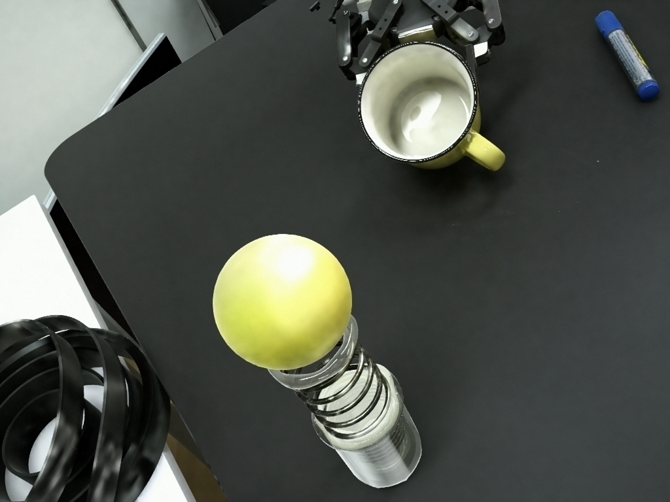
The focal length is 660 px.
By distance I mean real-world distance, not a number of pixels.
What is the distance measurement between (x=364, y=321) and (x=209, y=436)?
145 millimetres

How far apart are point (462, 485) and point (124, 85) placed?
1.196 metres

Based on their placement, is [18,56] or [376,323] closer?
[376,323]

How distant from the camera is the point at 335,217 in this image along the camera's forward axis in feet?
1.956

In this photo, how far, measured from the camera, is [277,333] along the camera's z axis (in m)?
0.312

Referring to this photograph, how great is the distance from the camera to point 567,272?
1.576 ft

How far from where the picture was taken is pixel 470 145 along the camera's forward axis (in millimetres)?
514

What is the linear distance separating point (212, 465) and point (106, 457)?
75mm

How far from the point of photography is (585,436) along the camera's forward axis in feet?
1.315

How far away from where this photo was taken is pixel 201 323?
22.23 inches

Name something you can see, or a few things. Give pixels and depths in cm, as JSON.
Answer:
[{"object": "yellow enamel mug", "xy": [429, 89], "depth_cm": 59.1}]

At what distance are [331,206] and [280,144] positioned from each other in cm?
12.5

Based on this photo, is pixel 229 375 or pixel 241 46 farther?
pixel 241 46

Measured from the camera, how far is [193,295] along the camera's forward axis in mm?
590

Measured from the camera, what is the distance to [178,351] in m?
0.553

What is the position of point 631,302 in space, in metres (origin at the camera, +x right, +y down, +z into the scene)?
(0.202, 0.035, 0.449)

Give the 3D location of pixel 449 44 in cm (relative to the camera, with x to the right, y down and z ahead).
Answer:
(12.4, -22.5, 71.5)

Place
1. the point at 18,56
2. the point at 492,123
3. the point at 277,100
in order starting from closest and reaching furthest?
1. the point at 492,123
2. the point at 277,100
3. the point at 18,56
